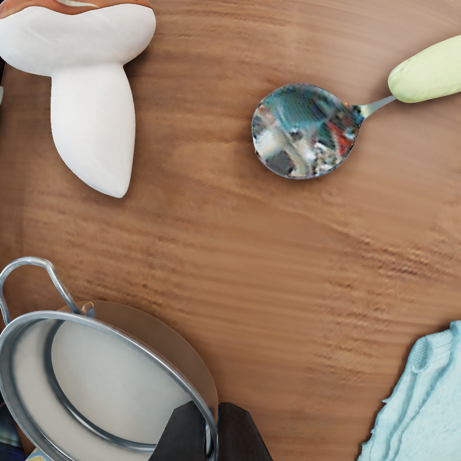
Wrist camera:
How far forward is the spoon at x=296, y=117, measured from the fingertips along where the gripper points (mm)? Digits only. 9
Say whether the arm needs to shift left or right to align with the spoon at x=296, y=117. right
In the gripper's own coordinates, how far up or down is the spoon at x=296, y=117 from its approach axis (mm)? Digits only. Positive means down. -112
